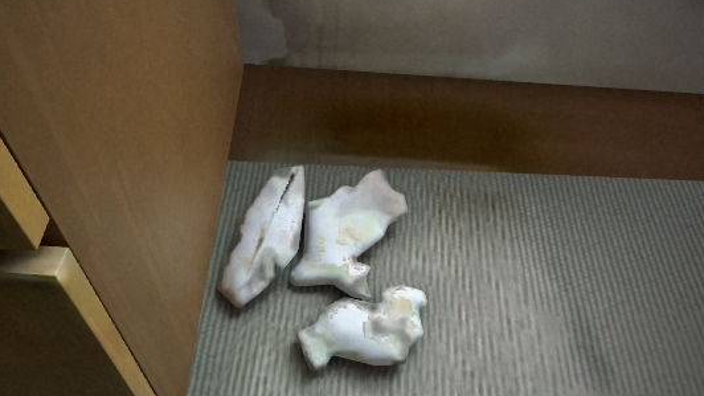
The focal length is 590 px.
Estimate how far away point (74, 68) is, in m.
0.27
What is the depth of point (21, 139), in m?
0.23
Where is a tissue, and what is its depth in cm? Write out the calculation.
Position in the image: (344, 338)
Edges: (299, 332), (420, 323)
Size in pixels = √((420 - 299)² + (332 - 323)²) = 121 px
True size ≈ 10.6 cm
Distance from the camera = focal length × true size / size in pixels = 590 × 10.6 / 121 = 51.7 cm
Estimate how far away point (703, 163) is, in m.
0.68
